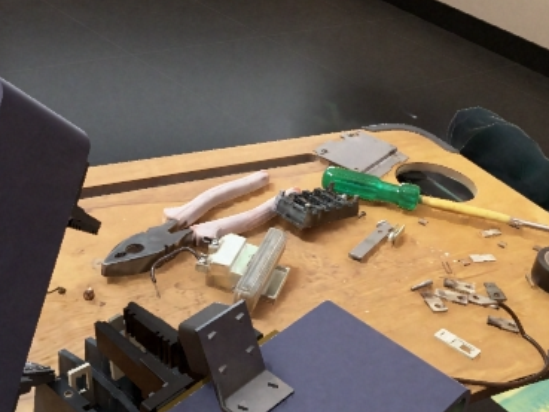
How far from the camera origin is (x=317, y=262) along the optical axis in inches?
26.74

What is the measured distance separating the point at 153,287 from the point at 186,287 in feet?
0.08

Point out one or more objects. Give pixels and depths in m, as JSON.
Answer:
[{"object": "white electrical component", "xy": [235, 264], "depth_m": 0.621}, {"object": "green screwdriver", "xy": [403, 191], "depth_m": 0.762}, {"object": "pliers", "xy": [143, 255], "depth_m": 0.625}, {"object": "grey metal cover plate", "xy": [354, 147], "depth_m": 0.859}]

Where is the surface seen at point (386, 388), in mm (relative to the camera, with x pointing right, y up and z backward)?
(48, -80, -371)

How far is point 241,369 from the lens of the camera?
36.6cm

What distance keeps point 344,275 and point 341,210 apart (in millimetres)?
80

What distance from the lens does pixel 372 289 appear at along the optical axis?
65.7 centimetres

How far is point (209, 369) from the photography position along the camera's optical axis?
35.5 cm

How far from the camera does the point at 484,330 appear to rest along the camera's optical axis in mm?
630

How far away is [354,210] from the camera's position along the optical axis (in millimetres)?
746

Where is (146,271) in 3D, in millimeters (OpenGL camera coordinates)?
(-93, -48, -632)

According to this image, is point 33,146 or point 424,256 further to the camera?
point 424,256

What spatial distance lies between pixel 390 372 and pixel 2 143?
0.19m

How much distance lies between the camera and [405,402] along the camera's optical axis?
1.197ft

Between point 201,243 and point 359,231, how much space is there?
14.5cm

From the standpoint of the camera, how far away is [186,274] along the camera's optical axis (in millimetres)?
639

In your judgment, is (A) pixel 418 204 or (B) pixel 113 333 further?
(A) pixel 418 204

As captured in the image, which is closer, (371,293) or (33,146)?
(33,146)
